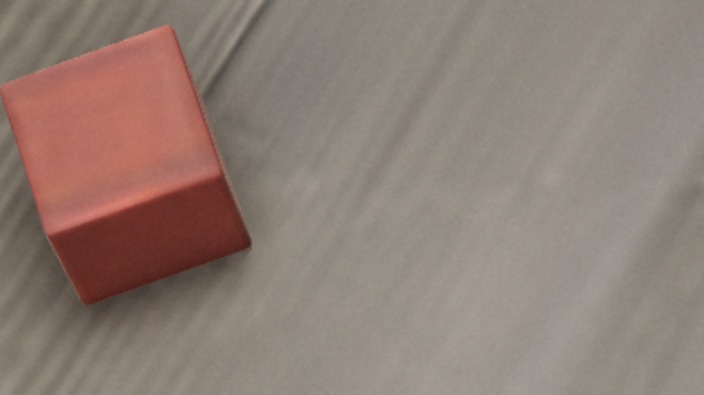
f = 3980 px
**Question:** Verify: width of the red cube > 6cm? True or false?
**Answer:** false

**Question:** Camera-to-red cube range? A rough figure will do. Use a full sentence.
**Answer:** Along the camera's viewing axis, the red cube is 63cm out.

